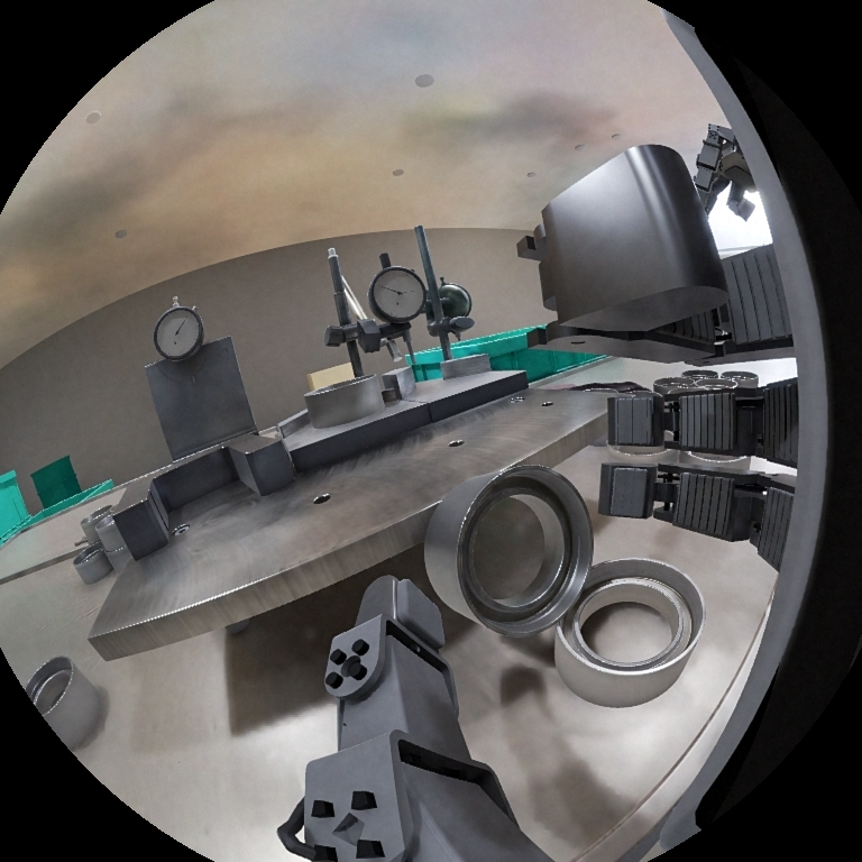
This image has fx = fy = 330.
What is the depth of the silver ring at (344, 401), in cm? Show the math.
Actual span ≈ 6.7 cm
Edge pixels: (308, 412), (381, 391)
Span in pixels = √((381 - 308)² + (412 - 391)²) = 76 px
Distance from the camera = focal length × actual span / span in pixels = 330 × 6.7 / 76 = 29.1 cm
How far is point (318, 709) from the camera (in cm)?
12.1
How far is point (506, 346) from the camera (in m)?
0.711
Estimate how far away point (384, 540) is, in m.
0.133
